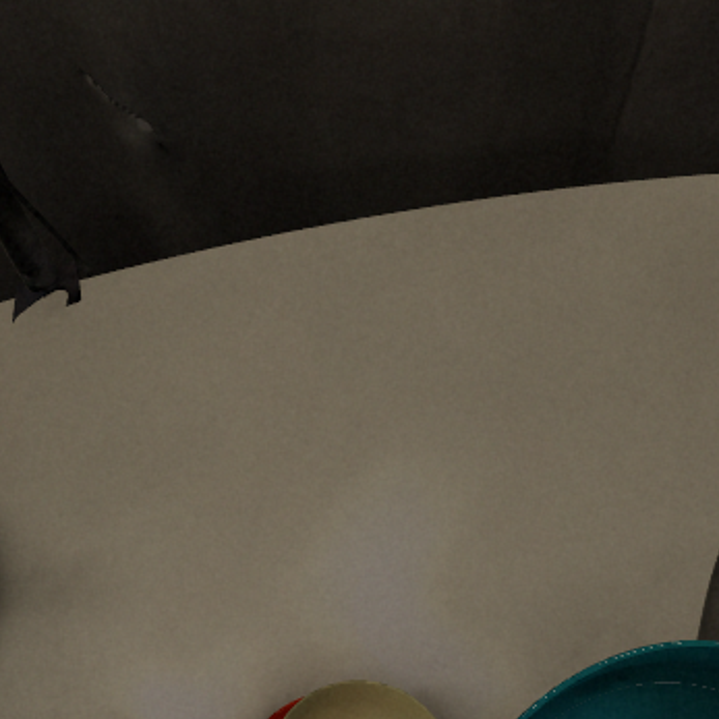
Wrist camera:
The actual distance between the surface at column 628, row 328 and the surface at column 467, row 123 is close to 0.359 m.
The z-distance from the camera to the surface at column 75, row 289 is 0.465 m.
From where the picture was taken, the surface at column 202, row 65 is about 0.587 m away.
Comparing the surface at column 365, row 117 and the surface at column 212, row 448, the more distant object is the surface at column 365, row 117.
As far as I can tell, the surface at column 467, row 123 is 0.673 m from the camera.
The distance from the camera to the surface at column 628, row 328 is 0.405 m.
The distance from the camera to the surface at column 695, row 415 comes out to 0.368 m.
